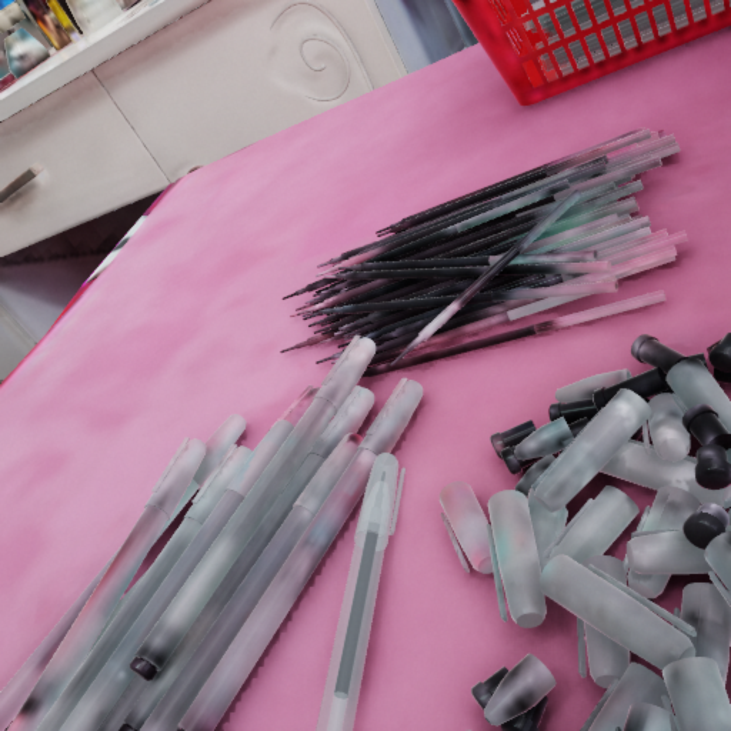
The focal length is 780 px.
- depth to the point at column 714, row 626 (centimetres): 17
- excess range of the red plastic basket at column 514, row 67 relative to the loose pen refill at column 417, row 263 (centimetres): 9
- larger camera distance the point at column 514, row 297 or the loose pen cap at column 514, row 553: point at column 514, row 297
- farther item, the point at column 234, row 117 vs the point at column 42, row 259: point at column 42, row 259
- line length the loose pen cap at column 514, row 553 to the red plastic basket at column 514, row 67 (centimetres): 32
- farthest of the point at column 576, row 459 and the point at column 341, row 184: point at column 341, row 184
